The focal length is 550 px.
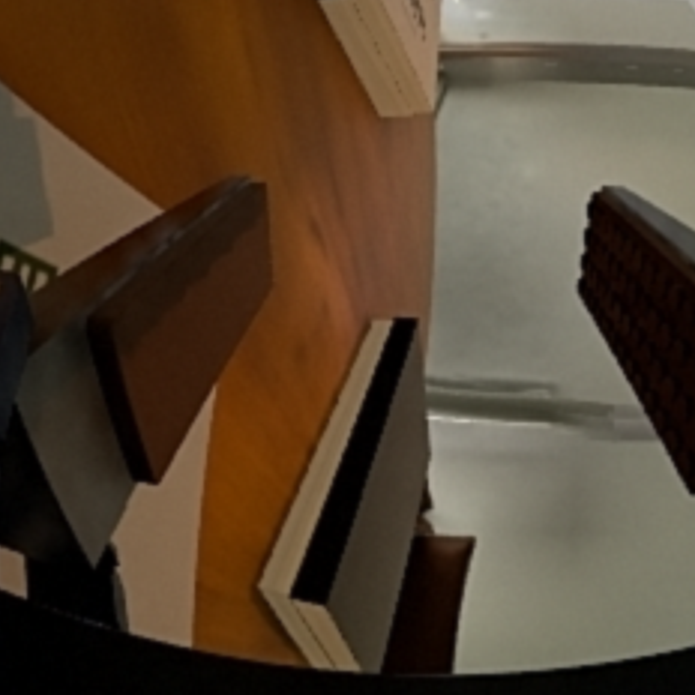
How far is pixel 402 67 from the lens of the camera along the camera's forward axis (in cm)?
31.7

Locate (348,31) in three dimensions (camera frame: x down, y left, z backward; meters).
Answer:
(-0.184, 0.004, -0.285)

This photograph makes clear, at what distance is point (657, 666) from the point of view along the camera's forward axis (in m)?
0.017

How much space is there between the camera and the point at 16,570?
9.6 centimetres

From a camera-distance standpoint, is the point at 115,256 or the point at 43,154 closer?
the point at 115,256

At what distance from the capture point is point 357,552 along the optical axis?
295 millimetres

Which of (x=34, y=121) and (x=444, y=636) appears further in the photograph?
(x=444, y=636)

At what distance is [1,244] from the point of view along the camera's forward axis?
0.089m

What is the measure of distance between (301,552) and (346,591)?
0.108 feet

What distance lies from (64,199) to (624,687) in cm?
11.9

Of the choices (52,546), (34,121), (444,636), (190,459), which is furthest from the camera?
(444,636)

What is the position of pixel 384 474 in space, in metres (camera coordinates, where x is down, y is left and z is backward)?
(0.081, -0.022, -0.344)

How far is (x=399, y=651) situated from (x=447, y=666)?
4.80 inches

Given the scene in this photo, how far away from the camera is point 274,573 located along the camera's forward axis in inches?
10.42

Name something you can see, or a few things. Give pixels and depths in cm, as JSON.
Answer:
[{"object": "black book", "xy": [325, 588], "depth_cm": 25.5}]

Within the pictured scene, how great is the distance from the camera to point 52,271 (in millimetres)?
103

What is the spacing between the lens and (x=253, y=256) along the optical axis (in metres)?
0.087
